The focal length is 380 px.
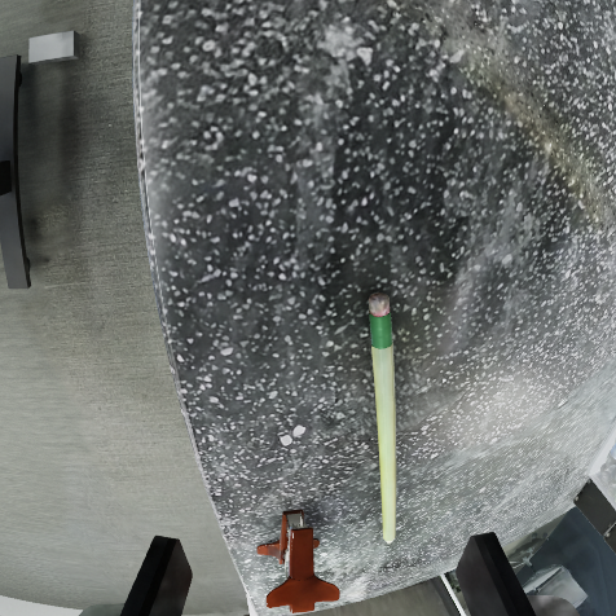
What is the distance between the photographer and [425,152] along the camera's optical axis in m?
0.11

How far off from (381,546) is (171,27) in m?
0.29

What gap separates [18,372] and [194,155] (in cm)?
132.8

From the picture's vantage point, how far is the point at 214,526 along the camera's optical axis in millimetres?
1534

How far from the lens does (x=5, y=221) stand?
73.8 cm

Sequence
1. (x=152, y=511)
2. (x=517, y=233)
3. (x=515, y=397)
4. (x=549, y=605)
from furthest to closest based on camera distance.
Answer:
1. (x=152, y=511)
2. (x=515, y=397)
3. (x=517, y=233)
4. (x=549, y=605)

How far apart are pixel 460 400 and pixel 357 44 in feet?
0.51

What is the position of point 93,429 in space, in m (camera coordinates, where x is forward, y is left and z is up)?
(1.160, 0.754, -0.446)

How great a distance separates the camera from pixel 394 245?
0.407ft

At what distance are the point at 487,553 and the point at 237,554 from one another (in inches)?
6.51

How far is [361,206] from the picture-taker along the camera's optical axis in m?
0.12

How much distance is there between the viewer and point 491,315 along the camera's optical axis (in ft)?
0.49

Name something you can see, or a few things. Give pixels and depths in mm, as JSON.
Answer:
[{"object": "pencil", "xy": [387, 462], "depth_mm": 164}]

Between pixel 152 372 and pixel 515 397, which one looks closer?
pixel 515 397

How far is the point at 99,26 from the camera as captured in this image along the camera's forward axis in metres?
0.65

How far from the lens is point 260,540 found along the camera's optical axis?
0.19 metres

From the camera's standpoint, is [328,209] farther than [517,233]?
No

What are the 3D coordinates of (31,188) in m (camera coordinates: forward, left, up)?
(0.786, 0.738, 0.297)
